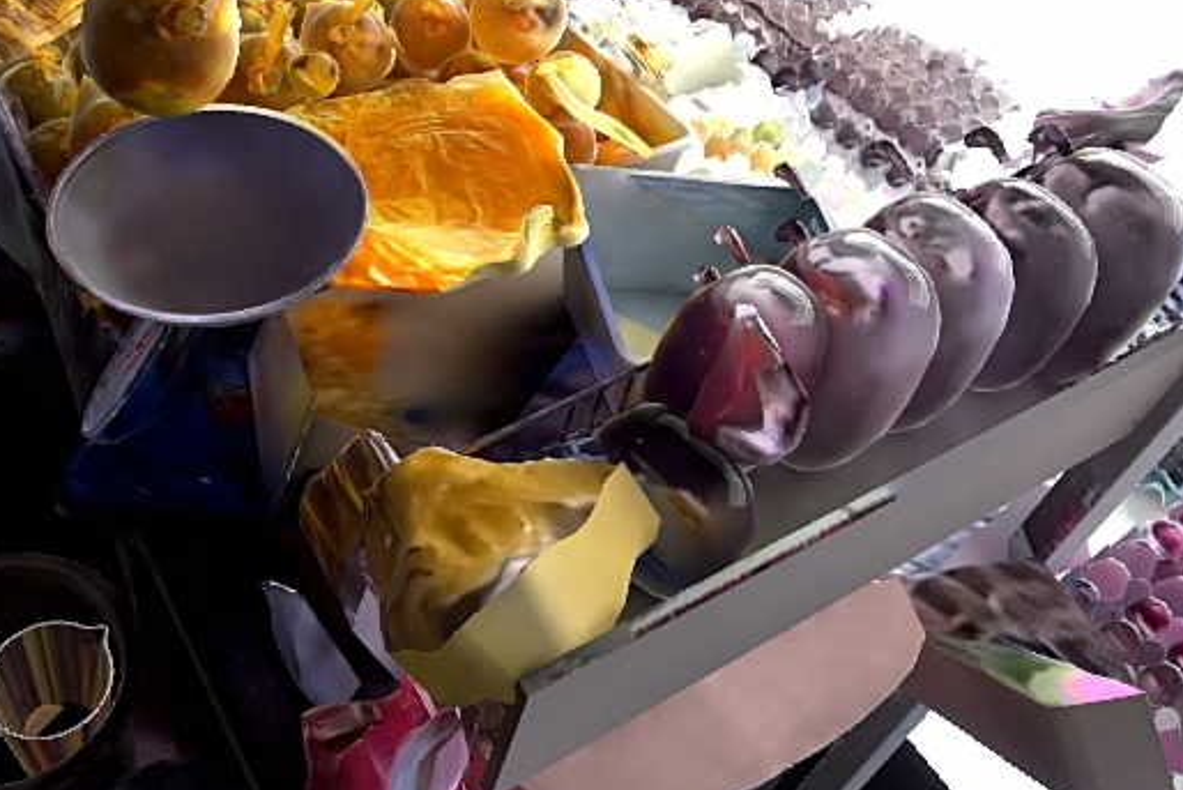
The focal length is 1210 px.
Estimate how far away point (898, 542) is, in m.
0.880
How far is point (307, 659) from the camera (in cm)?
102.6
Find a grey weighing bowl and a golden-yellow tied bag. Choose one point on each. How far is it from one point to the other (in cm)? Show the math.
Grey weighing bowl: pixel (141, 192), depth: about 108.3 cm
Golden-yellow tied bag: pixel (159, 14), depth: about 90.7 cm
Offset in the image plane: about 13.7 cm
Depth offset = 108.3 - 90.7 = 17.6 cm
Straight-line distance = sqrt(offset in the image plane^2 + depth offset^2) = sqrt(13.7^2 + 17.6^2) = 22.3 cm
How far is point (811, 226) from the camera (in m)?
1.431
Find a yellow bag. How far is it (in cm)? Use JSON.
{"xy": [505, 590], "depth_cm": 68.8}
